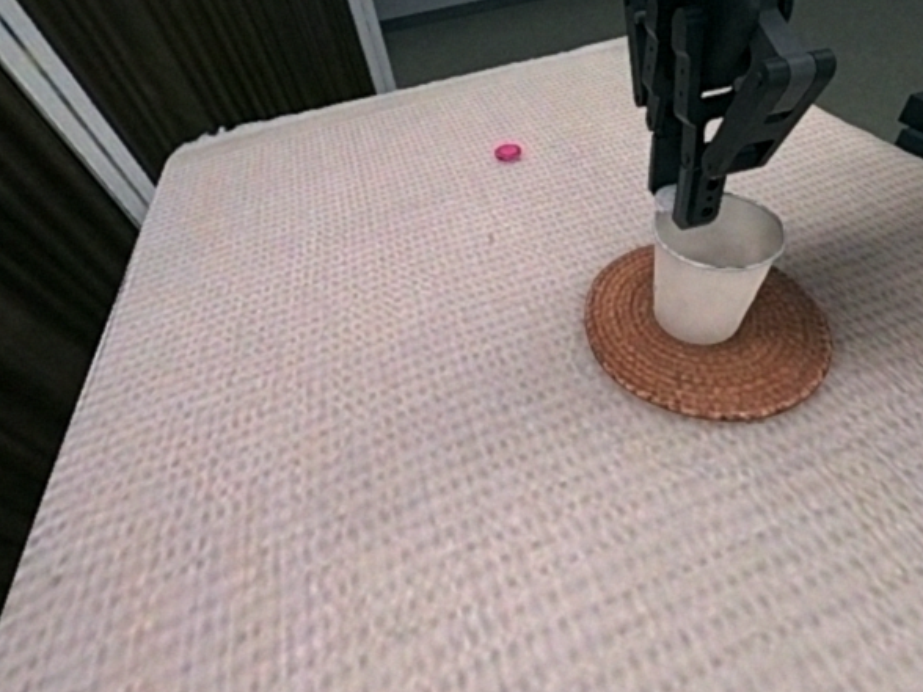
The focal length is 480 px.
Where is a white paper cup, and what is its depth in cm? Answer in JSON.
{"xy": [721, 292], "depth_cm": 26.7}
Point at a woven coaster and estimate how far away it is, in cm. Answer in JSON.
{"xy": [795, 333], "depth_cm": 30.8}
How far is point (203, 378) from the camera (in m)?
0.336
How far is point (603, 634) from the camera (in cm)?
21.2
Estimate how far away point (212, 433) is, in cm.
30.4
